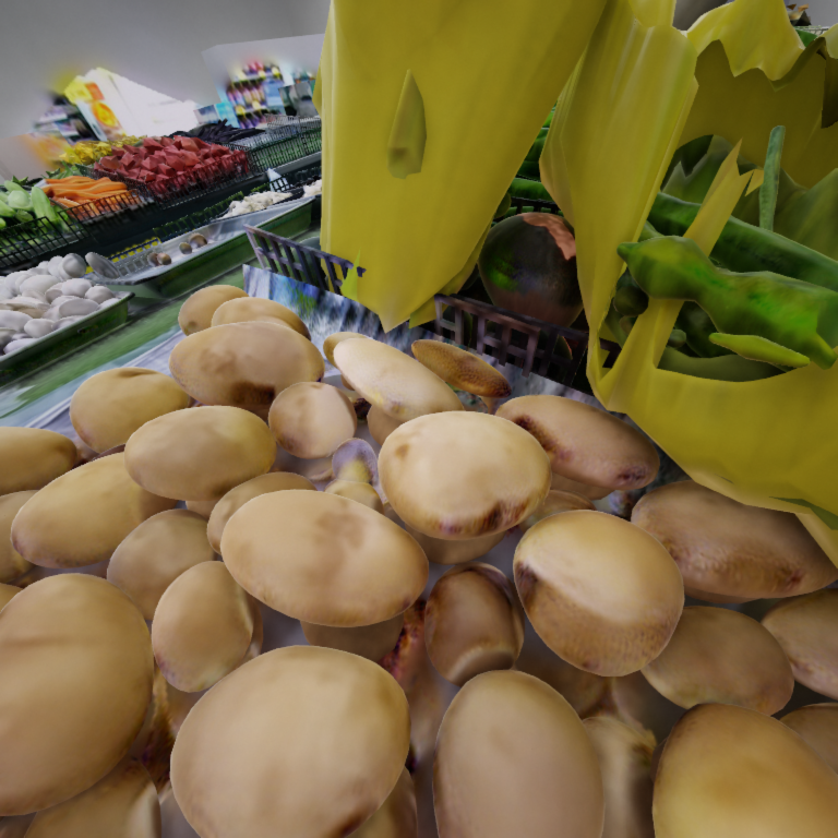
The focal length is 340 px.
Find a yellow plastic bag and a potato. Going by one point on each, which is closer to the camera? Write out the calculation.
Yellow plastic bag: at (480, 81), depth ≈ 19.0 cm
Potato: at (634, 611), depth ≈ 14.3 cm
Compare the depths: 14.3 < 19.0
Closer: potato
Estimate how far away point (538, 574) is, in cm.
16.3
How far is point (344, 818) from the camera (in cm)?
11.2
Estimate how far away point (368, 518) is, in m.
0.18
